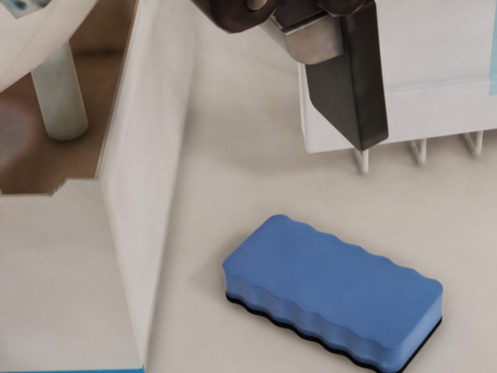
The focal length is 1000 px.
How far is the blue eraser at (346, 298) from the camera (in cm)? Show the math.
Real size ≈ 11.0 cm
Edges: (237, 247), (429, 338)
Size in the image = sqrt((429 - 237)^2 + (338 - 247)^2) = 212 px
Distance from the camera = focal length * real size / size in the image = 1000 * 11.0 / 212 = 51.9 cm
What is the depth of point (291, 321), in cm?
50.0
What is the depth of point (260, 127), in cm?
63.9
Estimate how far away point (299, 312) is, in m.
0.488
